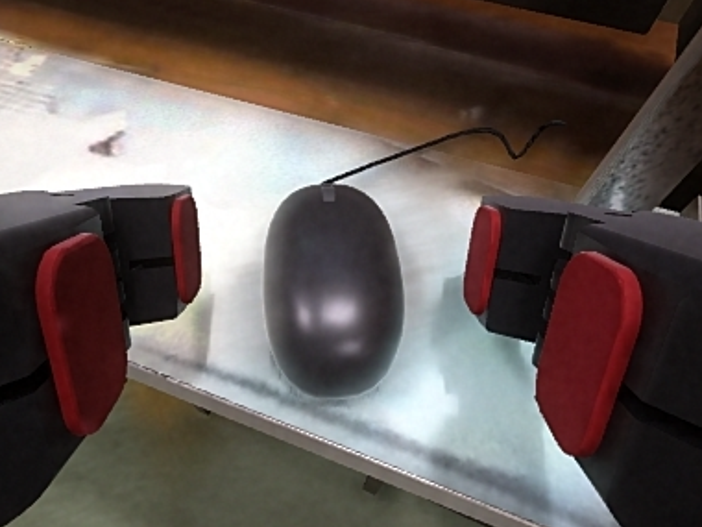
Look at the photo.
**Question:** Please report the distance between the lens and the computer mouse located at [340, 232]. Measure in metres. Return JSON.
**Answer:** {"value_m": 0.173}

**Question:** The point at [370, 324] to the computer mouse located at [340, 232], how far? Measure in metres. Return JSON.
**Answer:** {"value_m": 0.042}

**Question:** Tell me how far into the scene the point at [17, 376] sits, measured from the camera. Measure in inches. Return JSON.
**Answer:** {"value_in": 2.2}

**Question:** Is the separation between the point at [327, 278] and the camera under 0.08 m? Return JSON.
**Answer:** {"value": false}

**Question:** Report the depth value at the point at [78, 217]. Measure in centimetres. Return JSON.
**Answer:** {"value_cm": 7.8}

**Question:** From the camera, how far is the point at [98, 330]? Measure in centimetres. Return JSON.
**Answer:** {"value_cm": 7.5}

